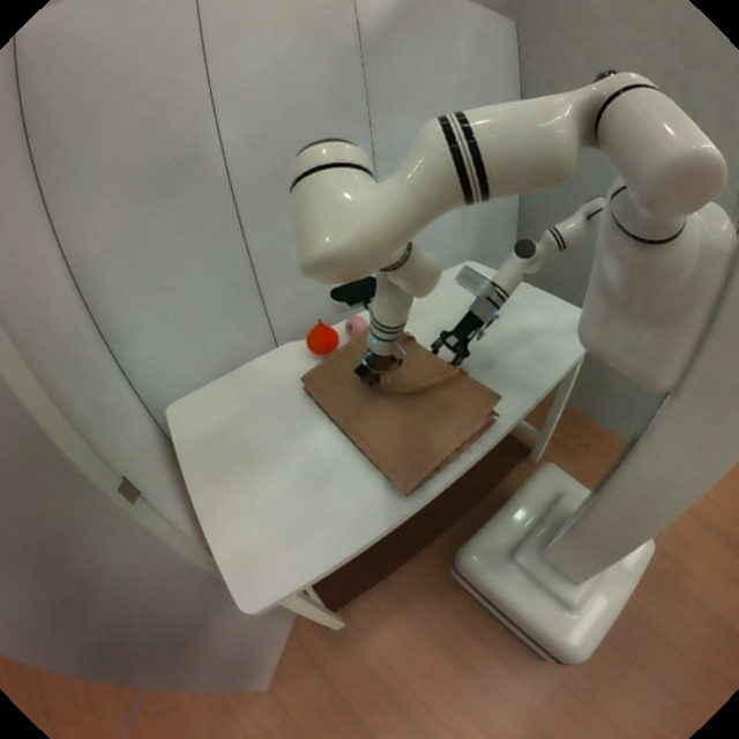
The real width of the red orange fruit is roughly 7.8 centimetres.
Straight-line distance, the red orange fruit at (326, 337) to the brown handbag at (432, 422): 36.4 centimetres.
